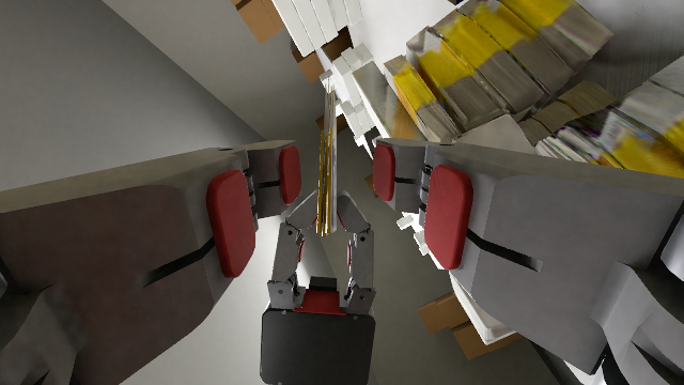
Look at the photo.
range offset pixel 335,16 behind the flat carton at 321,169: 69.7 centimeters
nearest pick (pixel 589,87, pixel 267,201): pixel 267,201
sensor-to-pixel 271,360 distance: 27.7 centimeters
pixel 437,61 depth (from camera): 30.2 centimeters
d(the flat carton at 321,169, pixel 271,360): 28.0 centimeters
